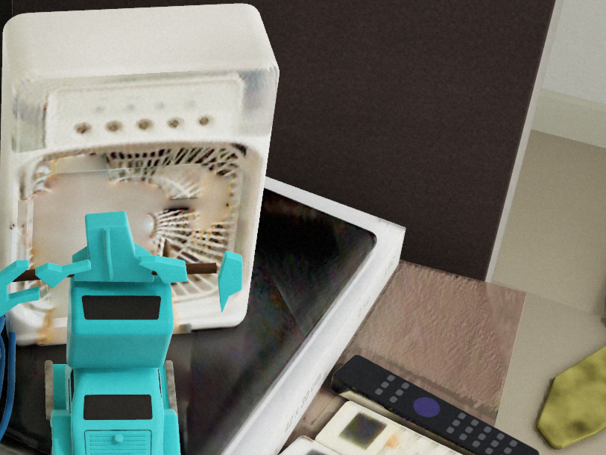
Quick one: depth of the olive cloth seen at (589, 399) (m)? A rough figure will do.
2.6

What's the straight distance from pixel (27, 352) over to the olive cloth seen at (589, 399) (m)? A rough figure will do.
1.3

Quick one: pixel (361, 311) or pixel (158, 57), which is farther out from the camera?
pixel (361, 311)

Quick sanity check: pixel (270, 66) more than 0.7 m out from the camera? Yes or no?
yes

